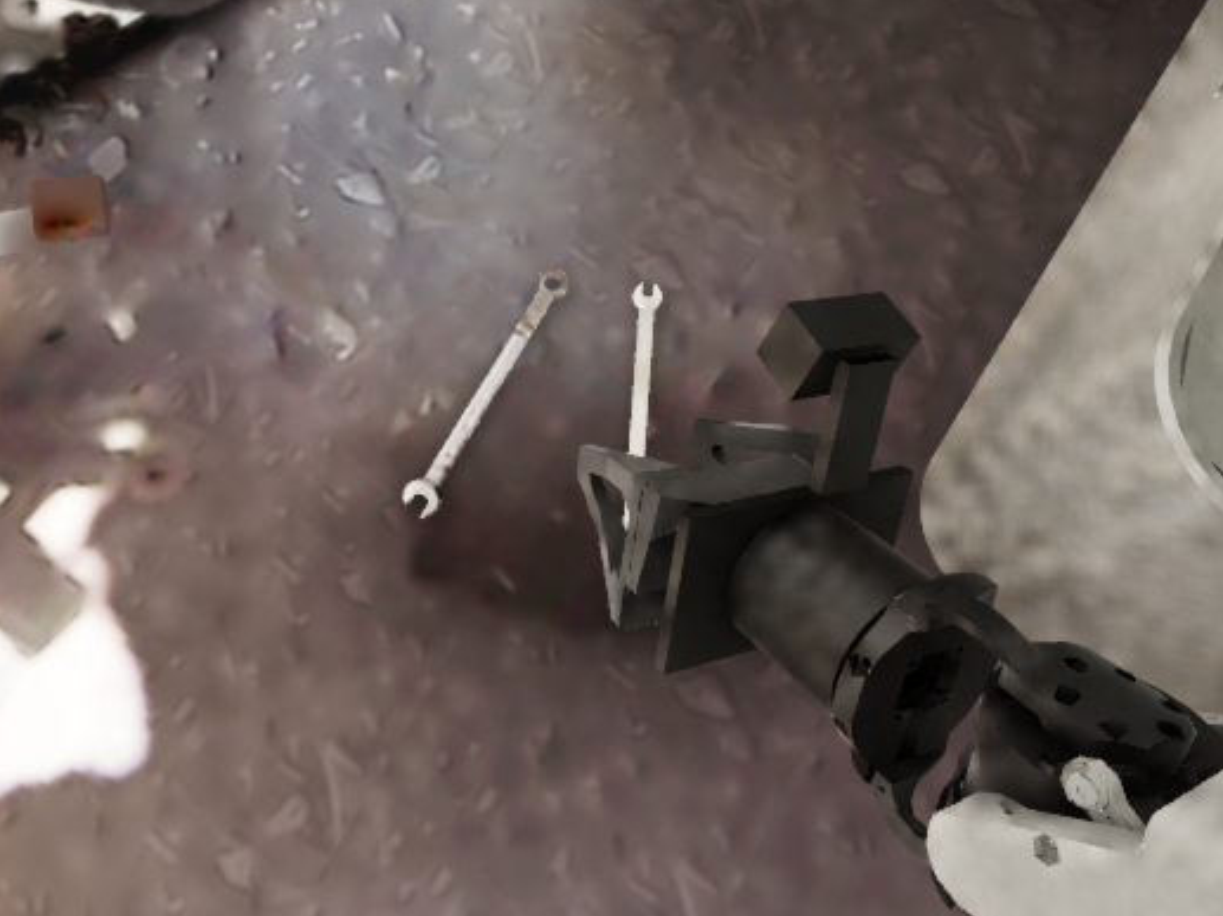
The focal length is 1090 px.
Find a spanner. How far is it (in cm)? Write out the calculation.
Location: (481, 398)
Endpoints: (423, 494), (556, 269)
Size in the image = √((556 - 423)² + (494 - 269)²) = 261 px
True size ≈ 14.6 cm
Distance from the camera = focal length · true size / size in the image = 1090 · 14.6 / 261 = 61.0 cm
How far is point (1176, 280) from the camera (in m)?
0.354
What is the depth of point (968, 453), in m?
0.466
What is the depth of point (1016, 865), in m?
0.267
